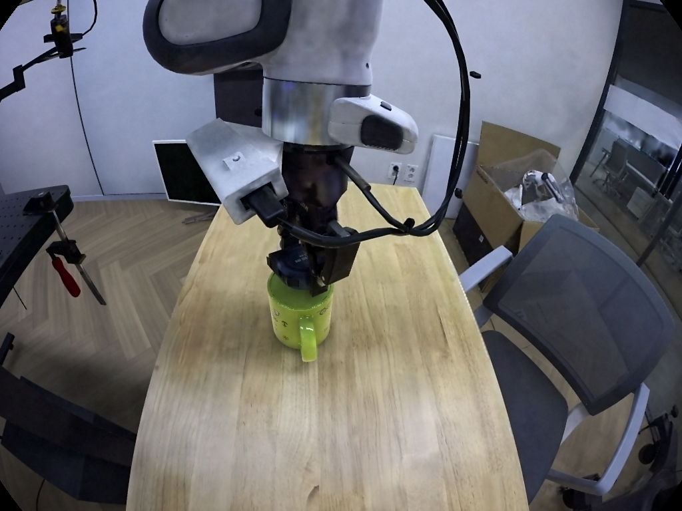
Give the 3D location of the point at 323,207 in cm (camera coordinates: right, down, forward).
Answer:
(-1.5, -4.2, 24.0)

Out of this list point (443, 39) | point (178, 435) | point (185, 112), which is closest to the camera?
point (178, 435)

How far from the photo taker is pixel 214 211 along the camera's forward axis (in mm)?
1675

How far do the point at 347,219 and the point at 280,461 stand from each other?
0.490 m

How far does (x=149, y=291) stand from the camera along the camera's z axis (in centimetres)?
119.8

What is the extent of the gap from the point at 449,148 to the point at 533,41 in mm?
945

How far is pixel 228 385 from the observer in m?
0.326

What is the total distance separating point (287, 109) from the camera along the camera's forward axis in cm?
17.7

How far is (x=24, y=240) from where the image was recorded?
0.221m

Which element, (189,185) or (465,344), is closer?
(465,344)

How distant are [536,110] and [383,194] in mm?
1572

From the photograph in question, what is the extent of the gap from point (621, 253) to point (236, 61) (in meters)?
0.776

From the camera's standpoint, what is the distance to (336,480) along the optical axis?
0.253 metres

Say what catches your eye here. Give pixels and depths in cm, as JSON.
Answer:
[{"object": "office chair", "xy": [619, 312], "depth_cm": 40.6}]

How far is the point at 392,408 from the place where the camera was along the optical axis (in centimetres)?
32.7

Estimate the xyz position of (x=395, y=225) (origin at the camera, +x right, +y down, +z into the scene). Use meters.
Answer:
(0.037, -0.020, 0.188)

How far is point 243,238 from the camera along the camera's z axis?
0.542 metres

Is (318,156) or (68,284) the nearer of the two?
(318,156)
